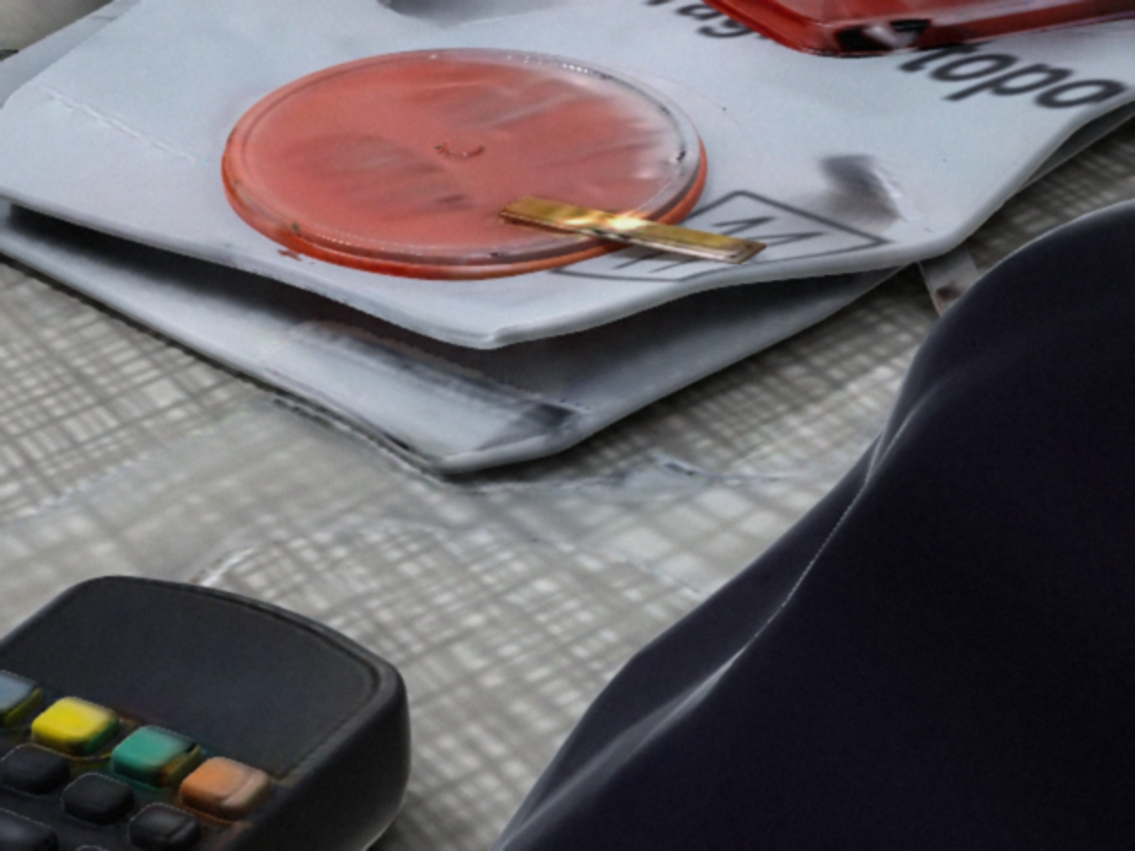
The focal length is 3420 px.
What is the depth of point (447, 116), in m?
0.46
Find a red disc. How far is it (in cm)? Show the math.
Position in the image: (488, 195)
Opposite edges: (221, 179), (703, 148)
Size in pixels = sqrt((703 - 221)^2 + (179 - 148)^2) = 483 px
True size: about 6.3 cm
Distance from the camera = focal length * true size / size in pixels = 3420 * 6.3 / 483 = 44.6 cm
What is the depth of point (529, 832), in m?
0.23
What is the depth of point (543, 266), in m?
0.42
